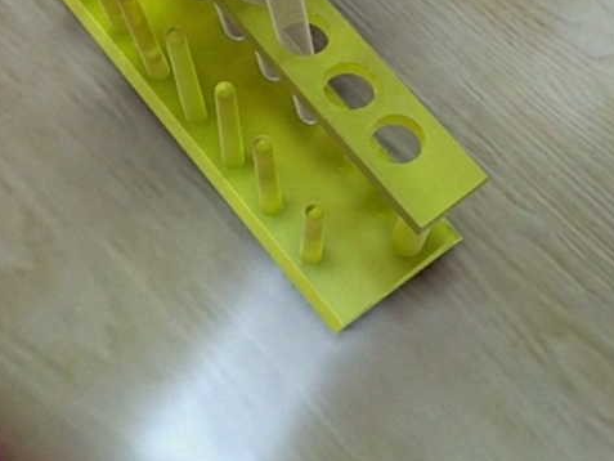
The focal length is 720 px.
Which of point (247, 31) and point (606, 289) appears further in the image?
point (606, 289)

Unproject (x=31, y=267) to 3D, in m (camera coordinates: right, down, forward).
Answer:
(-0.127, 0.017, 0.372)

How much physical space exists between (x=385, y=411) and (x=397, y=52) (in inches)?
8.04

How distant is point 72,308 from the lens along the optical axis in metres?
0.37

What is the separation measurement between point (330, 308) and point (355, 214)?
0.05m

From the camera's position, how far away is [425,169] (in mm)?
296

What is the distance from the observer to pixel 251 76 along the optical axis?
397 mm

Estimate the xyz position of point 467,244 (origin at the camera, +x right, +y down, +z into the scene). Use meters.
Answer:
(0.087, 0.007, 0.377)

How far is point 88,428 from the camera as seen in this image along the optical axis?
1.141ft

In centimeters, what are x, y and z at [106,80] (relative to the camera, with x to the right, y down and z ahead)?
(-10.3, -8.0, 40.6)

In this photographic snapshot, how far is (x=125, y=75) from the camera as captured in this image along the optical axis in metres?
0.40

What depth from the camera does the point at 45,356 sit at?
14.11 inches

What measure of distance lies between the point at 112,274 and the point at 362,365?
12.8cm

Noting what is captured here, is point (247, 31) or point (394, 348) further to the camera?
point (394, 348)

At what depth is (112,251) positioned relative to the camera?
0.38m

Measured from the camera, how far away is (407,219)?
294 millimetres

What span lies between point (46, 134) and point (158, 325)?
11.6 cm

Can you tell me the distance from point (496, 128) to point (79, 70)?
228 millimetres

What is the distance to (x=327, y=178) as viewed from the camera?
0.38 meters

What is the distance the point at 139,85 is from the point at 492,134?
19.2 cm
